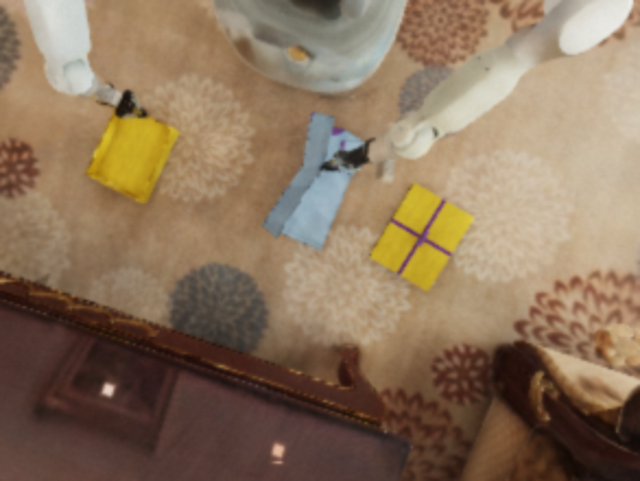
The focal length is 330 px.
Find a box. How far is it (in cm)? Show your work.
Pixel: (143, 160)
Edge pixels: (113, 189), (150, 116)
Apparent span = √((150 - 113)² + (189 - 116)²) = 82 px
True span ≈ 29.5 cm
Distance from the camera = focal length · true span / apparent span = 330 · 29.5 / 82 = 118.7 cm
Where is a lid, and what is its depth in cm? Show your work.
Pixel: (429, 226)
Edge pixels: (397, 275), (443, 200)
Apparent span = √((443 - 397)² + (275 - 200)²) = 88 px
True span ≈ 29.9 cm
Distance from the camera = focal length · true span / apparent span = 330 · 29.9 / 88 = 112.1 cm
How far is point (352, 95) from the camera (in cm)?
115.0
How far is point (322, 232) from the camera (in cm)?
117.1
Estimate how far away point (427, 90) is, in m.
1.135
